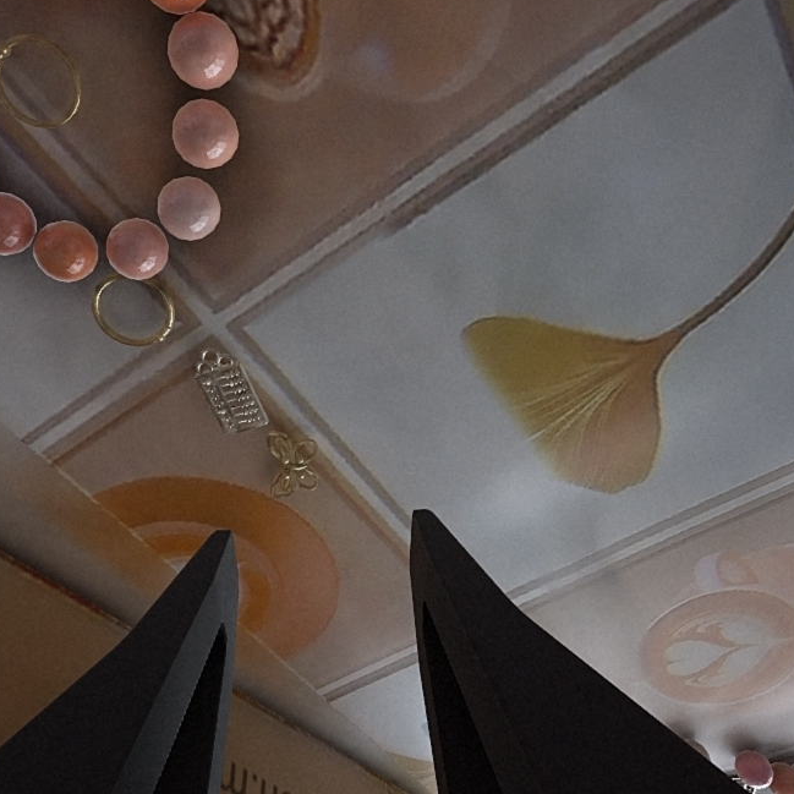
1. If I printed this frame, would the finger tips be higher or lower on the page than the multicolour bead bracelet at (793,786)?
The finger tips are higher in the frame.
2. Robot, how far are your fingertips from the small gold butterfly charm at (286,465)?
It's 23 millimeters.
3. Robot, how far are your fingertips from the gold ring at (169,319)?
It's 48 millimeters.
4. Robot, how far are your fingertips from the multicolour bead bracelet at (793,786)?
It's 171 millimeters.
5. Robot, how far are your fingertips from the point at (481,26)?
It's 86 millimeters.
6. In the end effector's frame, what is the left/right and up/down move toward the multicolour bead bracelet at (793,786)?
In the tool frame, pointing the fingers straight at the multicolour bead bracelet at (793,786) calls for a shift of 132 millimeters to the right and 109 millimeters down.
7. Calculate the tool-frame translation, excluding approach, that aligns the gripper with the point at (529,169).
The in-plane displacement from the gripper axis to the point at (529,169) amounts to 34 millimeters to the right and 59 millimeters up.
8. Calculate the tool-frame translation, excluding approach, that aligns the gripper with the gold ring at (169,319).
It's 27 millimeters to the left and 34 millimeters up.
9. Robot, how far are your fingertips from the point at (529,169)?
It's 72 millimeters.
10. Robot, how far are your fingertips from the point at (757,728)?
It's 156 millimeters.
